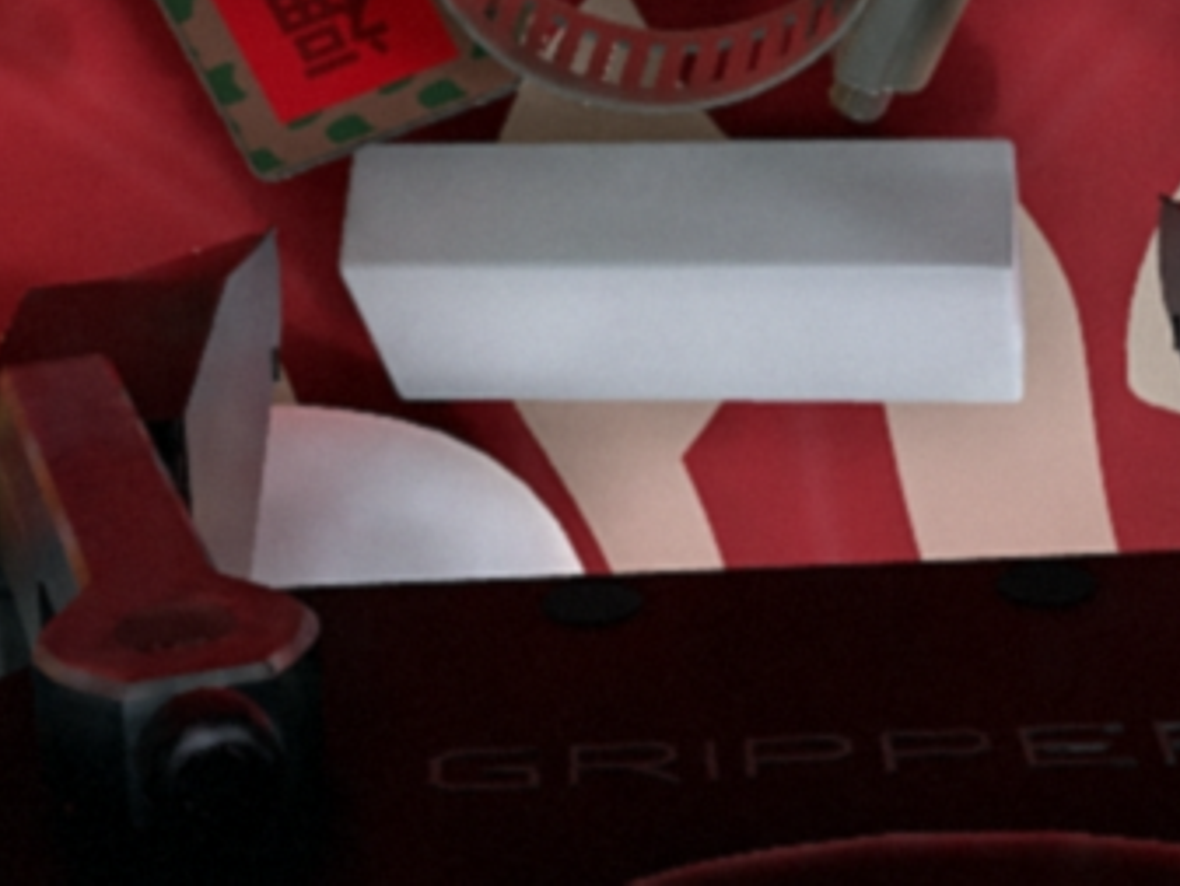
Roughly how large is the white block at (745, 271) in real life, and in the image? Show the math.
Actual size: about 5.1 cm
Endpoints: (339, 271), (1022, 271)
Apparent size = 1022 - 339 = 683 px
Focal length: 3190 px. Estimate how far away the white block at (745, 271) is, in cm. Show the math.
Depth = focal length * actual size / apparent size = 3190 * 5.1 / 683 = 23.8 cm
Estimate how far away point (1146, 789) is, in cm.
12.2
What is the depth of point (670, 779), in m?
0.123
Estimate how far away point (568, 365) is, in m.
0.250
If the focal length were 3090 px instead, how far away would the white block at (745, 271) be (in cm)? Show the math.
Depth = focal length * actual size / apparent size = 3090 * 5.1 / 683 = 23.1 cm
